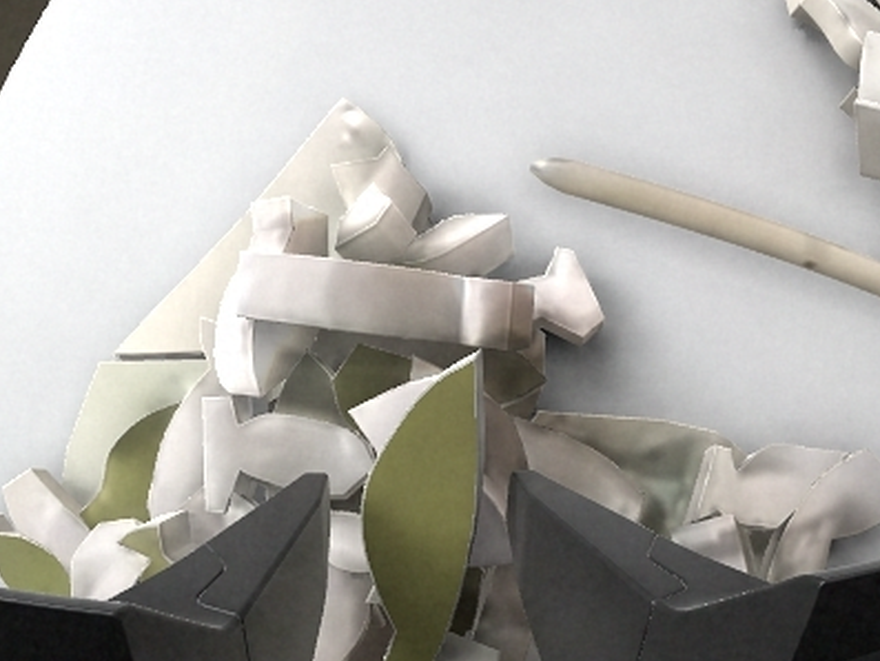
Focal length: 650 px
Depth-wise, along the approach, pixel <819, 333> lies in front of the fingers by 1.5in.
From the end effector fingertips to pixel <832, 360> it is 4.6in.
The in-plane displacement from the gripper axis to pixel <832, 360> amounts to 4.3in right and 0.6in up.
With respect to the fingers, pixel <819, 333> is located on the right.
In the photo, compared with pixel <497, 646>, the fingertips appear higher.
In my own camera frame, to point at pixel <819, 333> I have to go up.
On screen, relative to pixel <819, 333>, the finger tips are lower.
